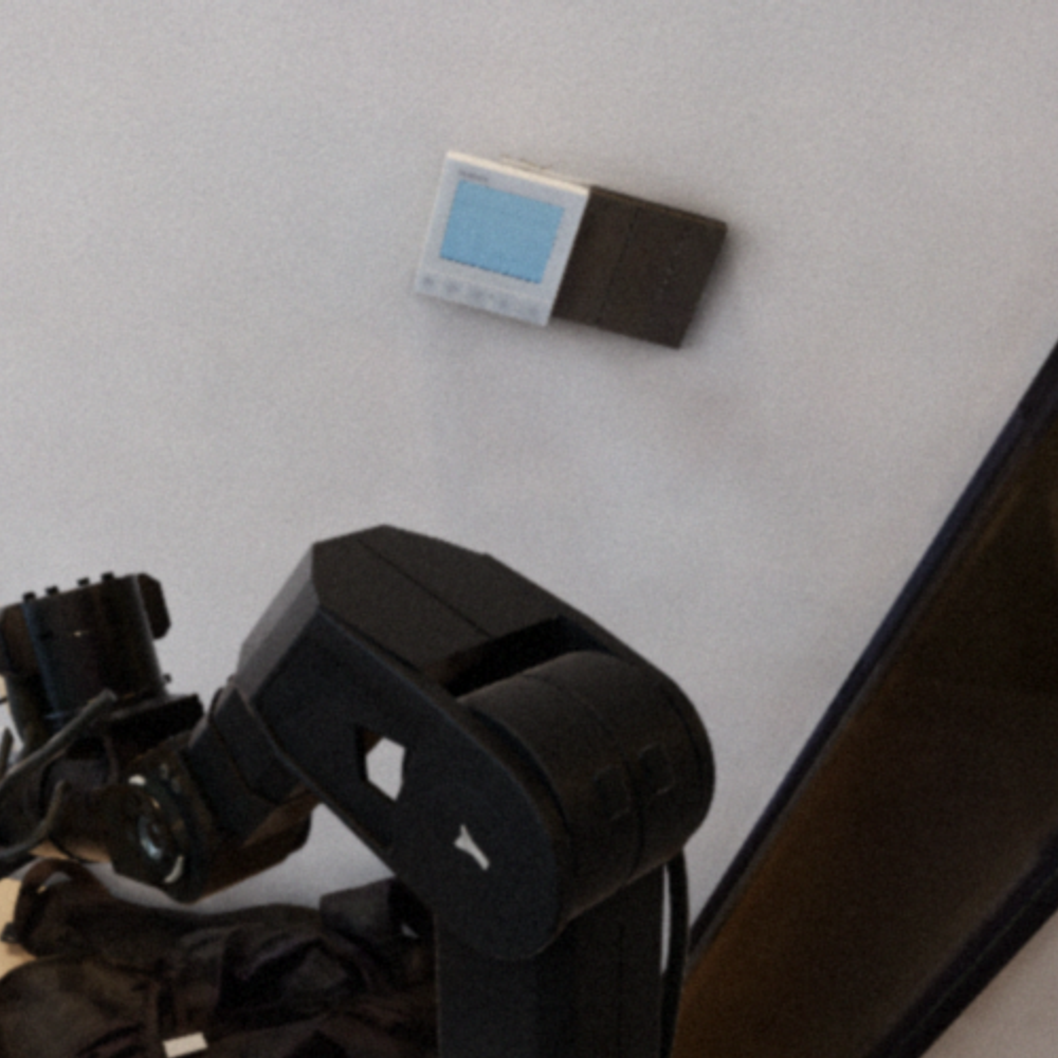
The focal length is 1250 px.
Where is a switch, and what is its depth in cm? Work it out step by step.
Pixel: (616, 214)
Opposite edges: (573, 321), (615, 197)
Size in the image = sqrt((615 - 573)**2 + (321 - 197)**2) = 131 px
Actual size ~ 8.1 cm
Distance = focal length * actual size / size in the image = 1250 * 8.1 / 131 = 77.3 cm
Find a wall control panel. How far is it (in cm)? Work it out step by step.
Pixel: (481, 238)
Opposite edges: (434, 209), (571, 245)
Size in the image = sqrt((571 - 434)**2 + (245 - 209)**2) = 142 px
Actual size ~ 8.5 cm
Distance = focal length * actual size / size in the image = 1250 * 8.5 / 142 = 74.8 cm
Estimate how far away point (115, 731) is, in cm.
50.0
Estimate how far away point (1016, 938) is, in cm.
110.8
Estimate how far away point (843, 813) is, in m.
1.052
